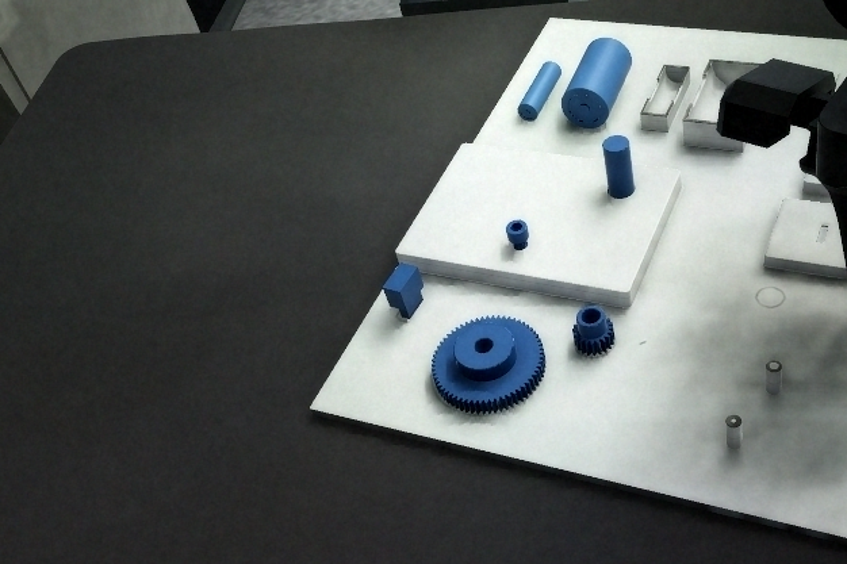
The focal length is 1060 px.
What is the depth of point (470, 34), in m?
0.827
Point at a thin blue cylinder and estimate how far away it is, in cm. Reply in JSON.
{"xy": [552, 73], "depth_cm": 74.2}
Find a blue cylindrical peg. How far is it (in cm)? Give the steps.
Position in the image: (617, 160)
Edge pixels: (614, 135), (622, 198)
Span in the image = sqrt((622 - 614)**2 + (198 - 135)**2) = 64 px
True span ~ 4.0 cm
Depth = focal length * true span / span in the image = 1060 * 4.0 / 64 = 66.2 cm
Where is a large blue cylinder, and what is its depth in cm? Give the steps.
Position in the image: (605, 68)
Edge pixels: (576, 124), (618, 40)
Span in the image = sqrt((618 - 576)**2 + (124 - 40)**2) = 94 px
True span ~ 6.6 cm
Depth = focal length * true span / span in the image = 1060 * 6.6 / 94 = 74.4 cm
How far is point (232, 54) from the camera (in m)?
0.866
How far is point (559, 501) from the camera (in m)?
0.533
